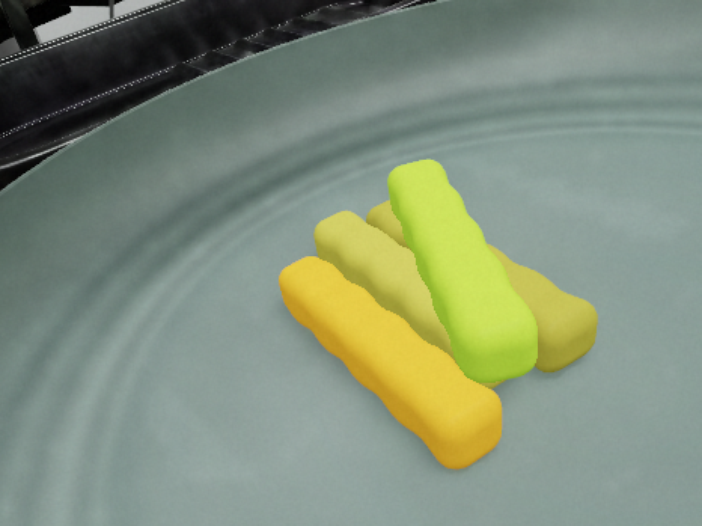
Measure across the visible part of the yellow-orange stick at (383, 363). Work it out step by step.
Actual span ~ 1.3 cm
Endpoints: (363, 385), (414, 331)
Span in the image = sqrt((414 - 363)**2 + (385 - 331)**2) = 74 px
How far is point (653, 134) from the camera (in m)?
0.155
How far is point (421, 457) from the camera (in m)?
0.096
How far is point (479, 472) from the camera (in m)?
0.092
